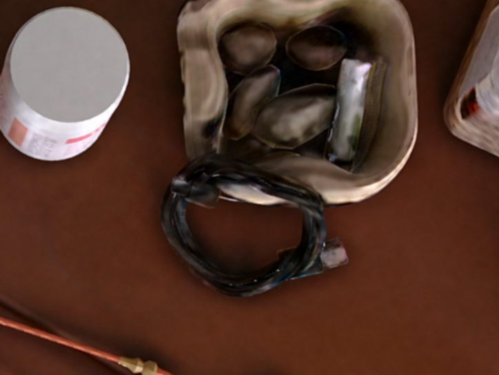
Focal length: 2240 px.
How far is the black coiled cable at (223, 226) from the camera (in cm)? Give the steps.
True size ≈ 7.3 cm
Edges: (170, 244), (318, 195)
Size in pixels = √((318 − 170)² + (244 − 195)²) = 156 px
Depth = focal length × true size ÷ size in pixels = 2240 × 7.3 ÷ 156 = 104.8 cm
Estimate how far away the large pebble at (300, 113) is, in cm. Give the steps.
True size ≈ 4.4 cm
Edges: (255, 136), (336, 96)
Size in pixels = √((336 − 255)² + (136 − 96)²) = 90 px
Depth = focal length × true size ÷ size in pixels = 2240 × 4.4 ÷ 90 = 109.5 cm
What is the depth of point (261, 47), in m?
1.059
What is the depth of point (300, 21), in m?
1.065
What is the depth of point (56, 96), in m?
0.969
